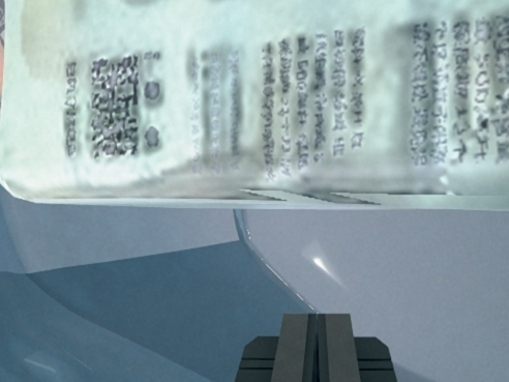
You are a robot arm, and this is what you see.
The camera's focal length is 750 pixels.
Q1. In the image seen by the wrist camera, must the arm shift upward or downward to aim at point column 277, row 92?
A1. Up, in the camera frame.

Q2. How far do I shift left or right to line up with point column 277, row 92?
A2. 10 mm left.

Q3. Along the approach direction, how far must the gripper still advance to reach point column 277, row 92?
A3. About 46 mm.

